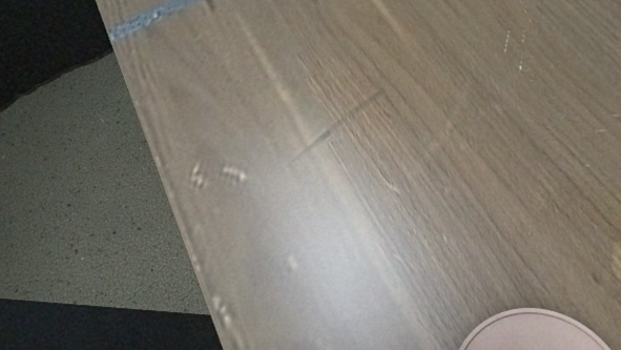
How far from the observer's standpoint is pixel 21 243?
149.4 centimetres

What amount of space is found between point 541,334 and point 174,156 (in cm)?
27.8

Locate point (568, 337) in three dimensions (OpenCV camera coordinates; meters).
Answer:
(0.141, 0.088, 0.143)

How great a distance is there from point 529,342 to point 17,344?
13.39 inches

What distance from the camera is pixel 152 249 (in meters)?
1.308

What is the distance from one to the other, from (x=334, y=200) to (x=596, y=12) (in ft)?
0.799

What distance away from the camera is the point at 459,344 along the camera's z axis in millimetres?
164

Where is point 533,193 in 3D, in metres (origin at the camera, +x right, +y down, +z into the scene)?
(0.144, 0.012, 0.187)

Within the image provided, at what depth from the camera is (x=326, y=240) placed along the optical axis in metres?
0.218

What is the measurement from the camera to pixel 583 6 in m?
0.236

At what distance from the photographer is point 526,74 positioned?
226mm

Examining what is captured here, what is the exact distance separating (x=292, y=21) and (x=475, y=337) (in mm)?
283

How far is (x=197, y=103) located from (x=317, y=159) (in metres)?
0.116

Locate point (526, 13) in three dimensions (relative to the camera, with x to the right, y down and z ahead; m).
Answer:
(0.171, -0.124, 0.249)

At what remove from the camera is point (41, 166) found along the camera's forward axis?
1643 mm

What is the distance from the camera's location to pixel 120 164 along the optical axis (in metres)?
1.529

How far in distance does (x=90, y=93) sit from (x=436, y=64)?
1811mm

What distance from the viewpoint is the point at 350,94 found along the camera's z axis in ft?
0.867
